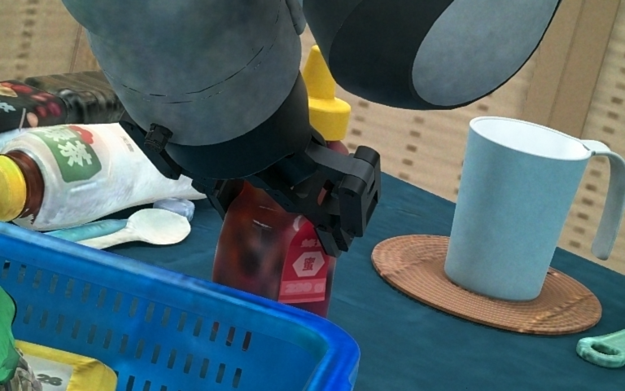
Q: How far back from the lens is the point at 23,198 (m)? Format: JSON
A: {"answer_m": 1.073}
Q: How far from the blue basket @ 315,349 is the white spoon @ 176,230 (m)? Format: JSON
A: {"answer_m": 0.393}
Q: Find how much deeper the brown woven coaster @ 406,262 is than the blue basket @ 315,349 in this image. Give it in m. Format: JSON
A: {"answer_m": 0.421}
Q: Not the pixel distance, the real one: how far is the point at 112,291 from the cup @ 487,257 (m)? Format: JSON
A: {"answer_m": 0.412}
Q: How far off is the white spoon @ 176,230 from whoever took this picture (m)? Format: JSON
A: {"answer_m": 1.172}
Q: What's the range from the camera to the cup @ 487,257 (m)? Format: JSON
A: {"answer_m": 1.172}
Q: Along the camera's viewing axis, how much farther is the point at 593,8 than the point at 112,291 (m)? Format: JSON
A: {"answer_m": 0.885}
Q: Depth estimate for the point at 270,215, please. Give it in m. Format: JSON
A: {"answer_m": 0.965}
